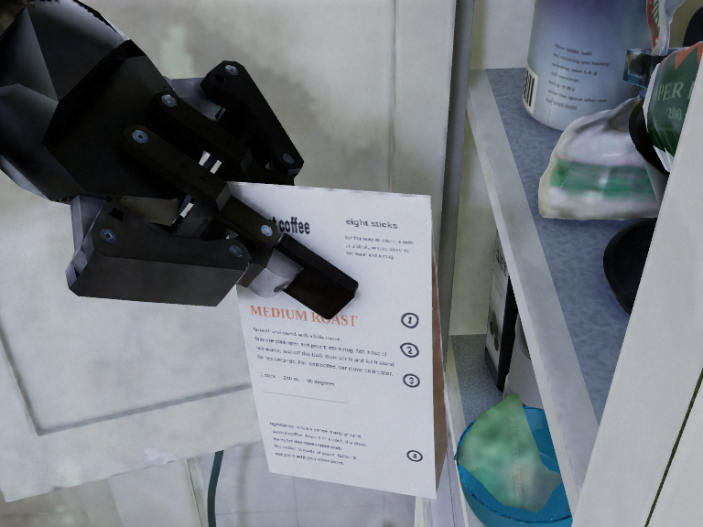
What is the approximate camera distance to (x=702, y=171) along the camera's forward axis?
0.640 ft

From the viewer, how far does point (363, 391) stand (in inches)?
14.45

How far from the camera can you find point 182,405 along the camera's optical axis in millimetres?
741

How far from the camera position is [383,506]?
3.386ft

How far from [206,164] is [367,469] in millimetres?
164

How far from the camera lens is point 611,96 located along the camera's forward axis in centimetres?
58.5

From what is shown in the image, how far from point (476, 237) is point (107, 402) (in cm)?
36.2

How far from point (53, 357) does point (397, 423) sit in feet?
1.301

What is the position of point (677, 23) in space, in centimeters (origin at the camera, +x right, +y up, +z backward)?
(25.8, 19.0, -66.6)

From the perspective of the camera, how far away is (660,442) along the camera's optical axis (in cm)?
22.6

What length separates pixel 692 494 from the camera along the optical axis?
0.672 feet

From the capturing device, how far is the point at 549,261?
1.635 feet

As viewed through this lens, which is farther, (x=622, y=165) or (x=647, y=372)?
(x=622, y=165)

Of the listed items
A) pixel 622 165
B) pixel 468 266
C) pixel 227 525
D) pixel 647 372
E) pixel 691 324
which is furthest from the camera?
pixel 227 525

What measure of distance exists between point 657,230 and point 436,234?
0.479m

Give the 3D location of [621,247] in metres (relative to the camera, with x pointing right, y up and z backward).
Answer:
(0.161, 0.010, -0.502)

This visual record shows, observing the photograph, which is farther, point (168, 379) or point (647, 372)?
point (168, 379)

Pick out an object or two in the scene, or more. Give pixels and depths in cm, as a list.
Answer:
- green sachet [501, 439]: 71.7 cm
